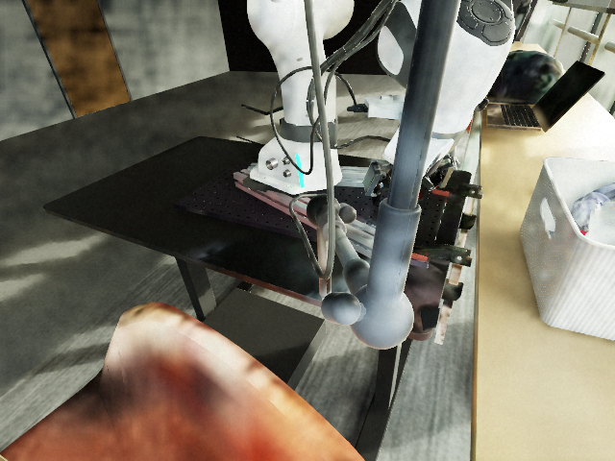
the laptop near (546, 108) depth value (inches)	49.5
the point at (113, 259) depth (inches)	74.5
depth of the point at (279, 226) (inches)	27.8
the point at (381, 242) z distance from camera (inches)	6.4
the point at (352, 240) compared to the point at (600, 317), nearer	point at (600, 317)
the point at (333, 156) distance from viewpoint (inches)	28.4
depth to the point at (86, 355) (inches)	53.8
